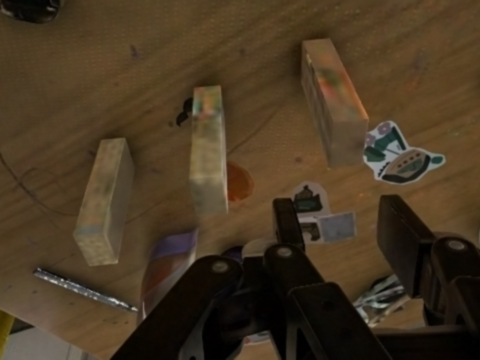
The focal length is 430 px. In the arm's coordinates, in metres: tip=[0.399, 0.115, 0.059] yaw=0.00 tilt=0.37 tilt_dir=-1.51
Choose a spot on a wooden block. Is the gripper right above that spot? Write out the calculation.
Wooden block: pixel (325, 102)
Going straight down, the gripper lands at: (295, 82)
Error right in the image: about 0.002 m
Error up in the image: about 0.026 m (as if seen from straight overhead; perspective puts the point's pixel below the landing spot)
Image right, in the arm's axes = (cos(yaw), sin(yaw)) = (cos(0.00), sin(0.00)) = (1.000, 0.000)
Image up, in the arm's axes = (-sin(yaw), cos(yaw)) = (0.000, 1.000)
Move = error right * image right + error up * image up = 0.002 * (1.000, 0.000) + 0.026 * (0.000, 1.000) = (0.002, 0.026) m
Target = tip + move = (0.399, 0.115) + (0.002, 0.026) = (0.401, 0.141) m
Length of the move = sqrt(0.002^2 + 0.026^2) = 0.026 m
Lined up (within 0.02 m)? 0.026 >= 0.02, so no
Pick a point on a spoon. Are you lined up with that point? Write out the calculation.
Spoon: pixel (65, 281)
Going straight down, the gripper lands at: (295, 82)
Error right in the image: about -0.177 m
Error up in the image: about -0.170 m
Image right, in the arm's axes = (cos(yaw), sin(yaw)) = (cos(0.00), sin(0.00)) = (1.000, 0.000)
Image up, in the arm's axes = (-sin(yaw), cos(yaw)) = (0.000, 1.000)
Move = error right * image right + error up * image up = -0.177 * (1.000, 0.000) + (-0.170) * (0.000, 1.000) = (-0.177, -0.170) m
Target = tip + move = (0.399, 0.115) + (-0.177, -0.170) = (0.222, -0.055) m
Length of the move = sqrt((-0.177)^2 + (-0.170)^2) = 0.245 m
Lined up (within 0.02 m)? 0.245 >= 0.02, so no
